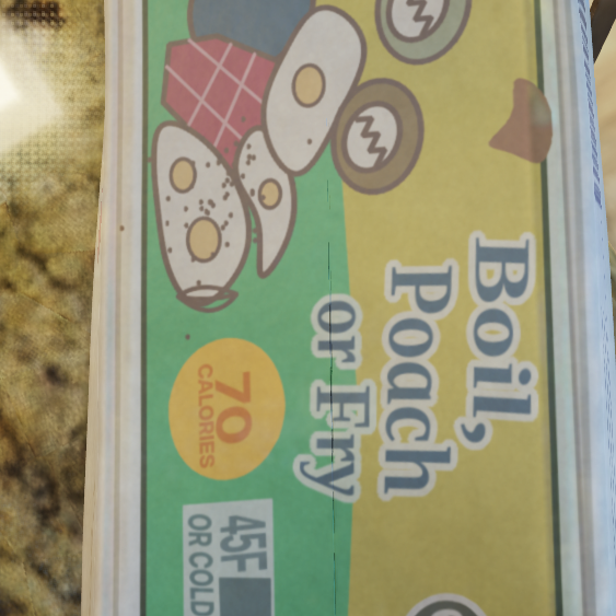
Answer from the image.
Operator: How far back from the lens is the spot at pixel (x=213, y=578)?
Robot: 5.6 in
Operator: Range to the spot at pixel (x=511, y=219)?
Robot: 5.6 in
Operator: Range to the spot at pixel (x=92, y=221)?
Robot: 8.9 in
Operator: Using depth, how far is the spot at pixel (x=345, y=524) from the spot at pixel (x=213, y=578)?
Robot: 1.0 in
